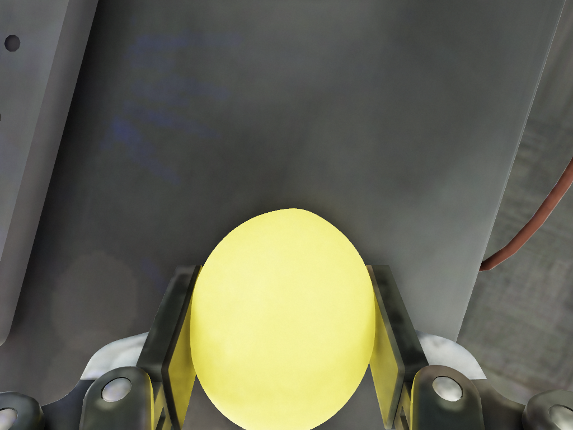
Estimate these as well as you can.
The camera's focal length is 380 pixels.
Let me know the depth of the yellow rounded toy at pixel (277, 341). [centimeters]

8.2 cm

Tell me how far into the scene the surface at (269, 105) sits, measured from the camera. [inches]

5.3 in

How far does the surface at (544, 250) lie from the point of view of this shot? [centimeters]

84.0 cm

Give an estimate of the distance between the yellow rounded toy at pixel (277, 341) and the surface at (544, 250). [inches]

37.6 in

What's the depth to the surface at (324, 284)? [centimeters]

8.6 cm

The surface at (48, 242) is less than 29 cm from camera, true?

Yes

